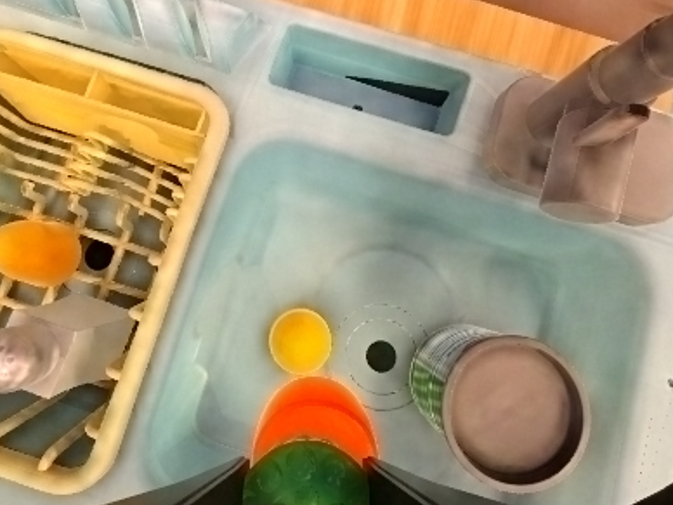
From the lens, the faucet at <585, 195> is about 13.8cm away.
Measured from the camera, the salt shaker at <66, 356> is 16.9cm away.
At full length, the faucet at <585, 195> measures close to 4.2cm.
